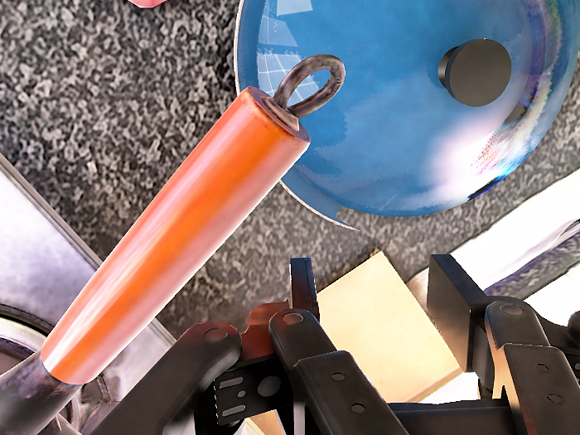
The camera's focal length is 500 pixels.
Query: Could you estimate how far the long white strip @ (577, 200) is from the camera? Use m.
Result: Approx. 0.466 metres
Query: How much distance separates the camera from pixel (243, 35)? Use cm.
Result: Approx. 40.3 centimetres
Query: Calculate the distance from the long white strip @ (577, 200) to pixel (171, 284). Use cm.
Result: Approx. 41.8 centimetres
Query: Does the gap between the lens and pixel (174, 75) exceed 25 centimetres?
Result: Yep
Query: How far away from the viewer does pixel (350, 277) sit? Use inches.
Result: Approx. 18.9 inches
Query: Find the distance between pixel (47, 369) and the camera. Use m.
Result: Approx. 0.219 metres
